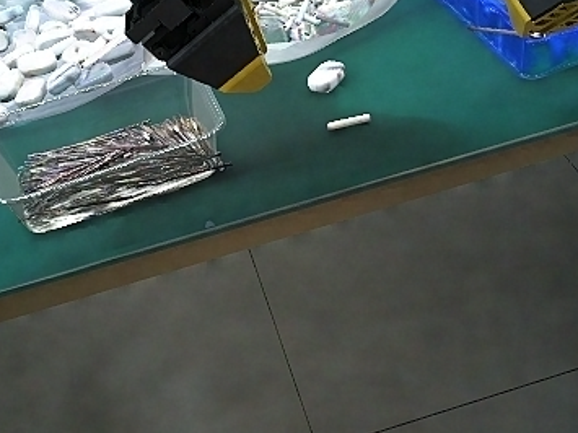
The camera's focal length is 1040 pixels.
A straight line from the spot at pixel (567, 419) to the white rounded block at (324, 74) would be eighty-three centimetres long.
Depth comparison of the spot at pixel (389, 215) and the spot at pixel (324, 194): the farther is the spot at pixel (389, 215).
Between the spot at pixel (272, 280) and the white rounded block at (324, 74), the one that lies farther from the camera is the spot at pixel (272, 280).
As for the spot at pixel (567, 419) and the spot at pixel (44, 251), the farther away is the spot at pixel (567, 419).
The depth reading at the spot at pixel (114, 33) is ninety-five centimetres.
